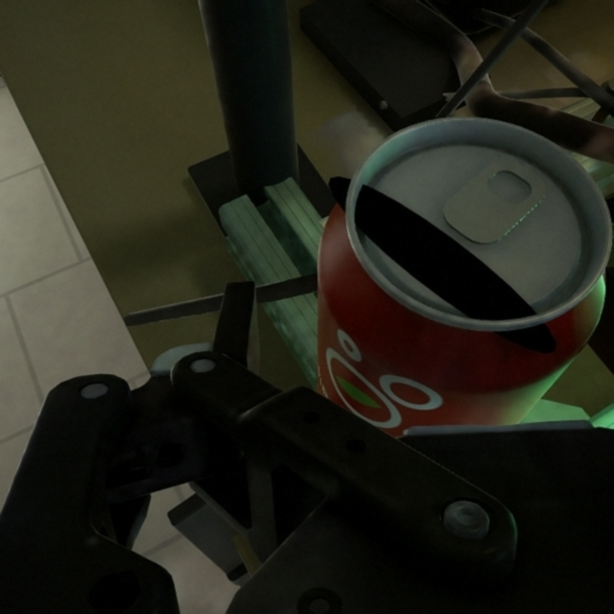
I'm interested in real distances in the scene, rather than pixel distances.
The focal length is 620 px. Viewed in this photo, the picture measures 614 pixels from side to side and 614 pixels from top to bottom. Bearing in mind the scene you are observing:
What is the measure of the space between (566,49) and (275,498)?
37.4 centimetres

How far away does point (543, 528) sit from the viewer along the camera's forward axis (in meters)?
0.08

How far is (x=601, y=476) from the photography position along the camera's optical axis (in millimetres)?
88

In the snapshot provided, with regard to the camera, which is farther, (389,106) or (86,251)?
(86,251)

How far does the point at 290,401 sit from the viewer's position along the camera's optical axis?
9.5 cm

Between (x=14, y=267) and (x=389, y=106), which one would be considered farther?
(x=14, y=267)

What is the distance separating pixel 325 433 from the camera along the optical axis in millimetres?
88

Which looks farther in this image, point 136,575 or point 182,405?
point 182,405

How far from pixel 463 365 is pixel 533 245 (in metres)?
0.03

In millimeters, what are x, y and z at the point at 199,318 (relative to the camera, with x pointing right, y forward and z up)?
(-51, 295, -5)

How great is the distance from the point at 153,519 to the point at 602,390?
905 millimetres

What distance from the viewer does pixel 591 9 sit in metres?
0.40

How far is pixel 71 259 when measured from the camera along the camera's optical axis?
128.4cm

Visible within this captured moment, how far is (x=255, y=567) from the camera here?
24.2 cm

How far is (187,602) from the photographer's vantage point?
96.7 centimetres

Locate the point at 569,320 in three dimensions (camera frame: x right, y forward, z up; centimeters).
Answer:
(5.1, 12.2, -0.3)

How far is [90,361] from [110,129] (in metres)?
0.89
